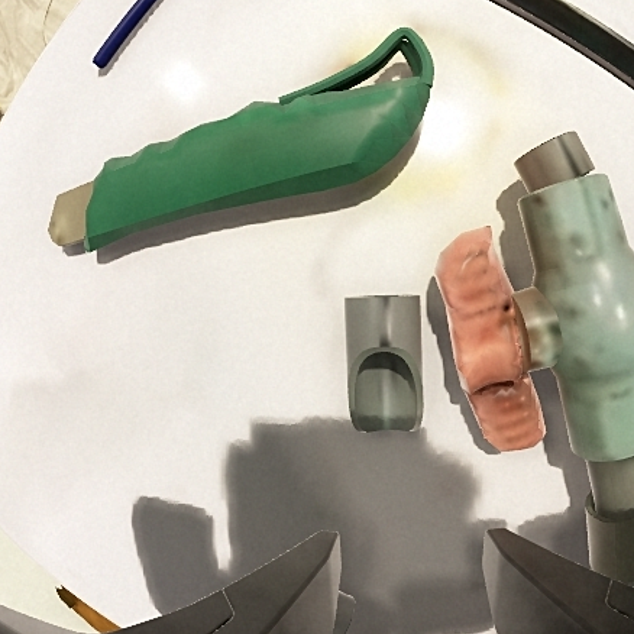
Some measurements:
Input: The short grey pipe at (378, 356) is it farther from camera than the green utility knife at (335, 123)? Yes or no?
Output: Yes.
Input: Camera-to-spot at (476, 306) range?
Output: 11.2 centimeters.
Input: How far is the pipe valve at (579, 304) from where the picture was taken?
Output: 9.7 centimeters.
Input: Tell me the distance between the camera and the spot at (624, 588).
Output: 4.1 centimeters.
